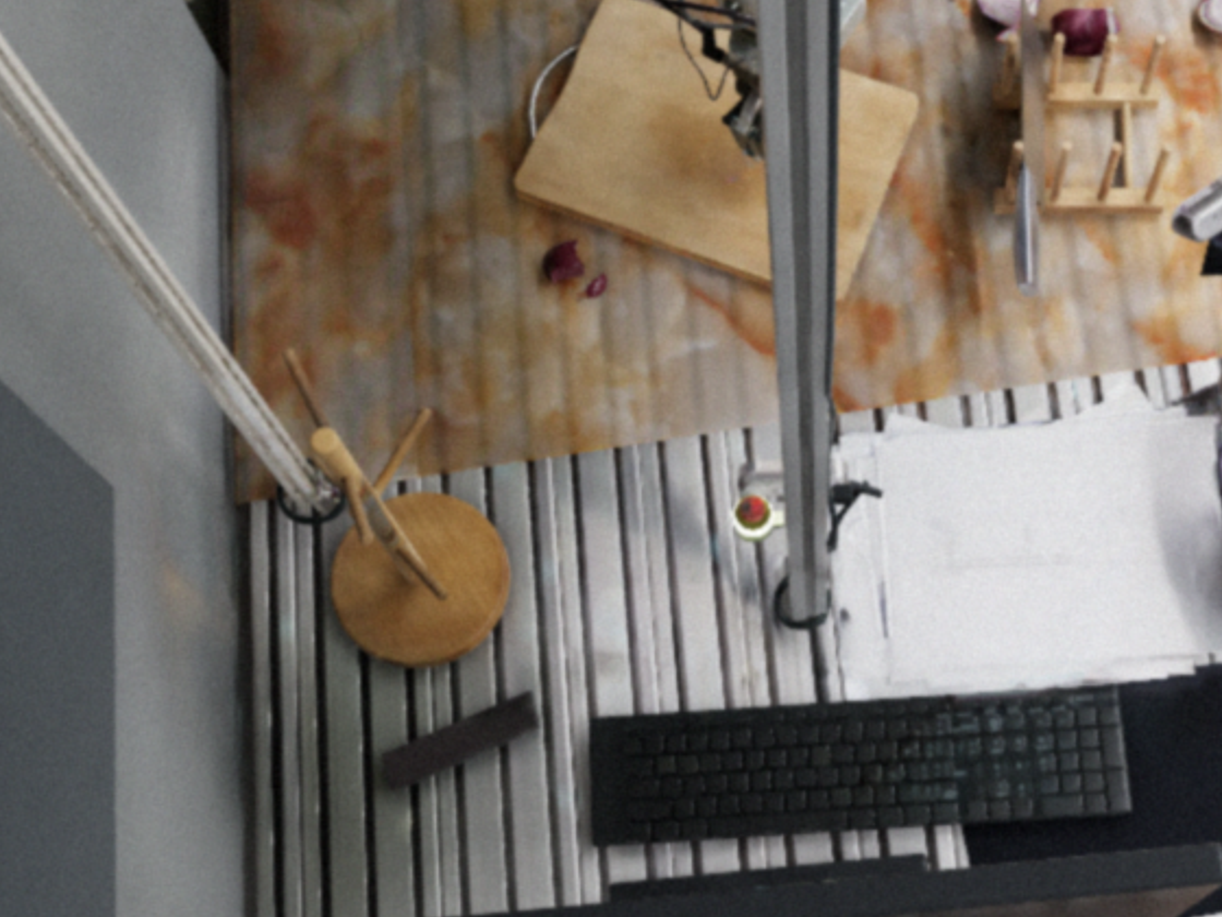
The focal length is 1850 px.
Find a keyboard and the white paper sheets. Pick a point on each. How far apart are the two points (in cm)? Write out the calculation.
Keyboard: pixel (629, 771), depth ≈ 157.7 cm
White paper sheets: pixel (1074, 590), depth ≈ 161.3 cm
Difference across the image ≈ 41.7 cm
Depth difference = 161.3 - 157.7 = 3.6 cm
Distance = √(difference across the image² + depth difference²) = √(41.7² + 3.6²) = 41.9 cm
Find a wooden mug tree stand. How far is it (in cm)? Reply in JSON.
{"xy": [433, 568], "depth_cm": 164.1}
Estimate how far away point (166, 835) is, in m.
1.420
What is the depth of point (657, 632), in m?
1.634
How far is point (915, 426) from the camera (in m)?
1.677
